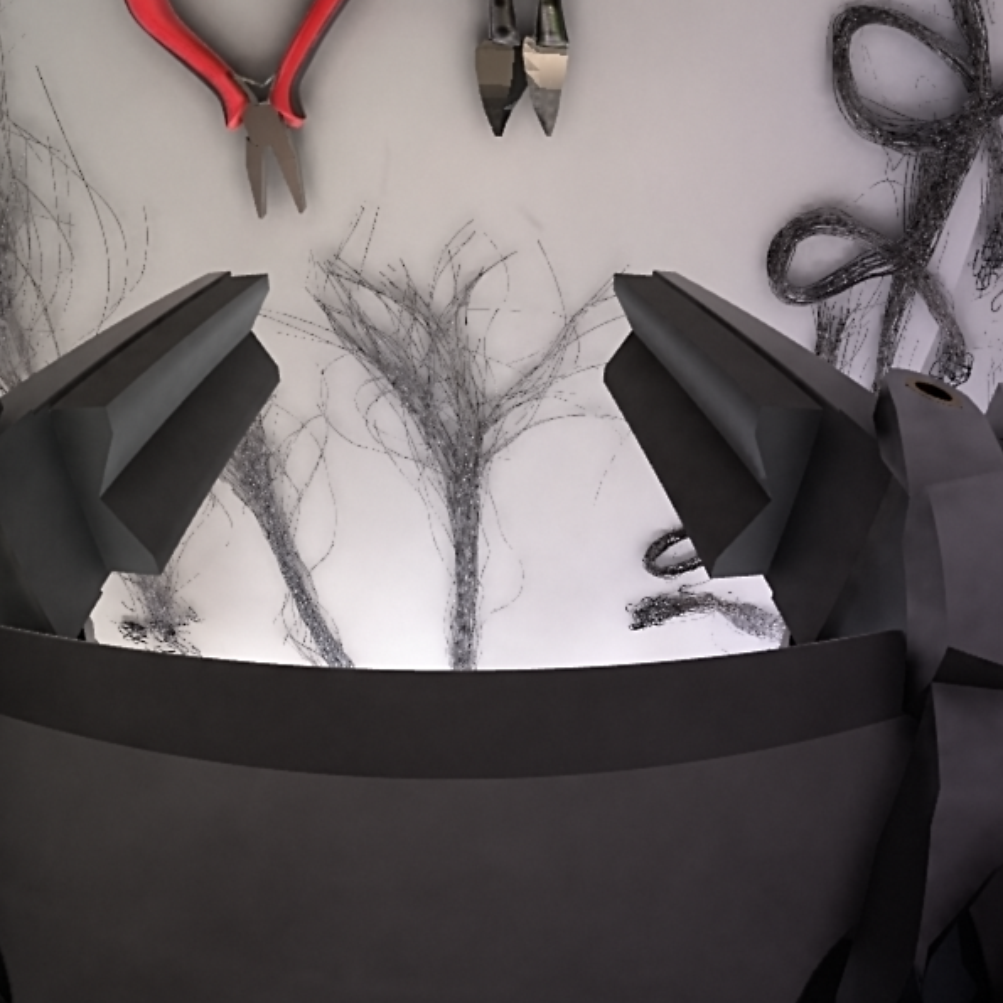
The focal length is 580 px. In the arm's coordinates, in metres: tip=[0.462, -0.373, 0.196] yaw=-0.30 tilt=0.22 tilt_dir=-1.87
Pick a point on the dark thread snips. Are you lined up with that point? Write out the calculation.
Dark thread snips: at (518, 73)
Spot straight below the gripper: (447, 166)
Gap right in the image ≈ 0.023 m
Gap up in the image ≈ 0.037 m
Image right, in the arm's axes = (cos(yaw), sin(yaw)) = (cos(-0.30), sin(-0.30)) = (0.955, -0.296)
Image up, in the arm's axes = (-sin(yaw), cos(yaw)) = (0.296, 0.955)
Move = gap right × image right + gap up × image up = 0.023 × (0.955, -0.296) + 0.037 × (0.296, 0.955) = (0.033, 0.029) m
Goal = tip + move = (0.462, -0.373) + (0.033, 0.029) = (0.495, -0.344) m
Length of the move = √(0.033² + 0.029²) = 0.044 m
Lined up (within 0.02 m)? 0.044 ≥ 0.02, so no
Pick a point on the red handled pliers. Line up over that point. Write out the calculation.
Red handled pliers: at (199, 56)
Spot straight below the gripper: (447, 166)
Gap right in the image ≈ -0.082 m
Gap up in the image ≈ 0.050 m
Image right, in the arm's axes = (cos(yaw), sin(yaw)) = (cos(-0.30), sin(-0.30)) = (0.955, -0.296)
Image up, in the arm's axes = (-sin(yaw), cos(yaw)) = (0.296, 0.955)
Move = gap right × image right + gap up × image up = -0.082 × (0.955, -0.296) + 0.050 × (0.296, 0.955) = (-0.064, 0.072) m
Goal = tip + move = (0.462, -0.373) + (-0.064, 0.072) = (0.398, -0.301) m
Length of the move = √((-0.064)² + 0.072²) = 0.096 m
Lined up before the move (within 0.02 m)? 0.096 ≥ 0.02, so no
